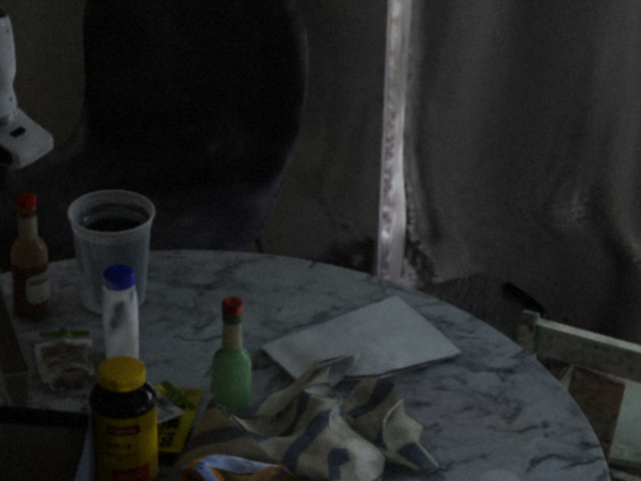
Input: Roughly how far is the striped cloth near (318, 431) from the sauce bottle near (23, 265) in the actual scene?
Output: Approx. 0.51 metres.
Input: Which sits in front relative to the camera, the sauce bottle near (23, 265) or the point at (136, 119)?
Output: The sauce bottle near (23, 265).
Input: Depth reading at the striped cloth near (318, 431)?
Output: Approx. 2.68 metres.
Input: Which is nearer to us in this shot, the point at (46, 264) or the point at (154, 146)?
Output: The point at (46, 264).
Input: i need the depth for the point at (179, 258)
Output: Approx. 3.14 metres.
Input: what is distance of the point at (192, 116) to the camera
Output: Approx. 4.01 metres.
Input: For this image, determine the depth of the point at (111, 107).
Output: Approx. 4.05 metres.
